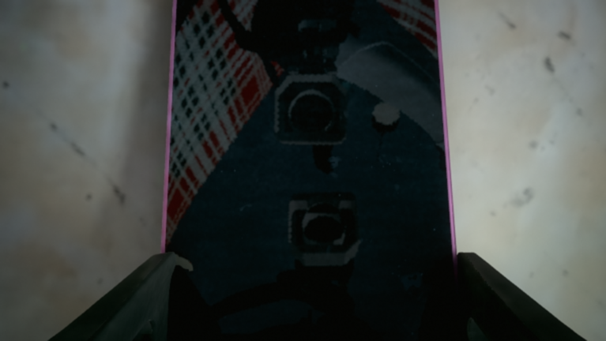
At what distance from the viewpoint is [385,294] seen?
0.099 metres

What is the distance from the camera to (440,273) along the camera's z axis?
0.100 m

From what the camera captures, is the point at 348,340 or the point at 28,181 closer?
the point at 348,340

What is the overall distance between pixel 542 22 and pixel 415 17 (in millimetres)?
62

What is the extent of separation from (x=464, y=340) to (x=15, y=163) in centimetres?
15.0

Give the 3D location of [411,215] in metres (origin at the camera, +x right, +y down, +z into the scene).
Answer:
(0.026, 0.011, 0.102)

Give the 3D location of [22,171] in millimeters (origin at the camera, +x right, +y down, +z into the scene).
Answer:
(-97, 0, 147)

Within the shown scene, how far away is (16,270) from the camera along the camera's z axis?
150 millimetres

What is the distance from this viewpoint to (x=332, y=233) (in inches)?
4.03

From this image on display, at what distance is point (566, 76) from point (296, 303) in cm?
12.1

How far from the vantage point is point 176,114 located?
109mm

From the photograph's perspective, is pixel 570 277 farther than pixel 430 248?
Yes

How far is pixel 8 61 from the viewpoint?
0.472 feet

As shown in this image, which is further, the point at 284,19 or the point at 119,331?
the point at 284,19

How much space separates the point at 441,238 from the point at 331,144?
3.5 centimetres

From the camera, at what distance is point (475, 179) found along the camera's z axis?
148mm

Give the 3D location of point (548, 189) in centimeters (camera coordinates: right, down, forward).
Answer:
(8.6, 0.7, 14.9)

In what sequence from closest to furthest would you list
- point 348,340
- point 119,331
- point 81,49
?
point 119,331 < point 348,340 < point 81,49

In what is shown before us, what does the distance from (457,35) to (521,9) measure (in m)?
0.023

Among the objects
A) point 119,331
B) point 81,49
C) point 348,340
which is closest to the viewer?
point 119,331

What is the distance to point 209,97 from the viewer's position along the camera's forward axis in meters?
0.110

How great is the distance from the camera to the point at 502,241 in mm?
150
